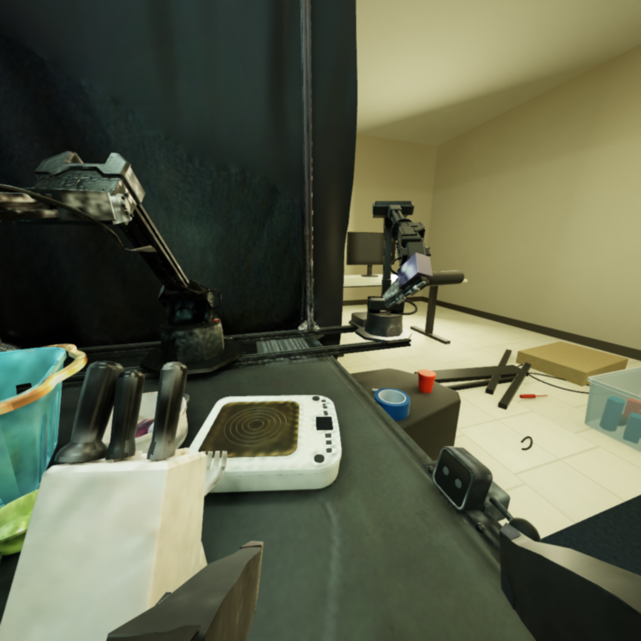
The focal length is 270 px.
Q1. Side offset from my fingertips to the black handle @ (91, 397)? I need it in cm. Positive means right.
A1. -16.0

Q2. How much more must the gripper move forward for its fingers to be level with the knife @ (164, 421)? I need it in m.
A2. 0.093

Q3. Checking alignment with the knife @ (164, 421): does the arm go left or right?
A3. left

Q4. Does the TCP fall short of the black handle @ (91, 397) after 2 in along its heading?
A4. yes

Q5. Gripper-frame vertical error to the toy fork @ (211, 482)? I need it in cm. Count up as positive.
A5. -7.1

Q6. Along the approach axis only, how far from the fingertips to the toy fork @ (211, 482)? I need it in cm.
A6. 15.3

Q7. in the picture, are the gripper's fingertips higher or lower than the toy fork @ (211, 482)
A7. lower

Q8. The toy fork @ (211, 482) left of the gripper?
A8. yes

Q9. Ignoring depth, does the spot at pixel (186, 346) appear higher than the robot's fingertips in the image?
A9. yes

